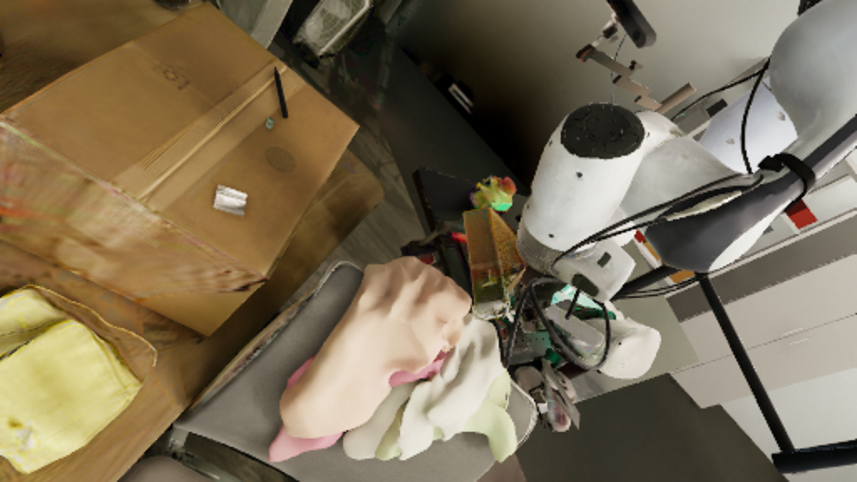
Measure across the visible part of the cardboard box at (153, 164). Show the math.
Real size ≈ 51.8 cm
Opposite edges: (85, 279), (236, 25)
Apparent size = √((236 − 85)² + (279 − 25)²) = 295 px
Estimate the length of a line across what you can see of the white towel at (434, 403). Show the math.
Real size ≈ 10.0 cm
Opposite edges: (412, 381), (460, 431)
Apparent size = √((460 − 412)² + (431 − 381)²) = 69 px
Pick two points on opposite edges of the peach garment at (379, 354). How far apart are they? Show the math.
Real size ≈ 28.6 cm
Opposite edges: (326, 435), (435, 269)
Apparent size = √((435 − 326)² + (435 − 269)²) = 199 px
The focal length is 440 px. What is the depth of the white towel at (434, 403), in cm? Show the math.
Depth = focal length × real size ÷ apparent size = 440 × 10.0 ÷ 69 = 63.8 cm
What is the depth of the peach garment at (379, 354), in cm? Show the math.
Depth = focal length × real size ÷ apparent size = 440 × 28.6 ÷ 199 = 63.2 cm
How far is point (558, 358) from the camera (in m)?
0.816
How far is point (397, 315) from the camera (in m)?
0.576
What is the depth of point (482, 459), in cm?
71.5
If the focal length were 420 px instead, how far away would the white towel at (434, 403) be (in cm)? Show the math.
Depth = focal length × real size ÷ apparent size = 420 × 10.0 ÷ 69 = 60.9 cm
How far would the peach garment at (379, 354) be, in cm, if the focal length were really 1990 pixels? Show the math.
Depth = focal length × real size ÷ apparent size = 1990 × 28.6 ÷ 199 = 286.0 cm
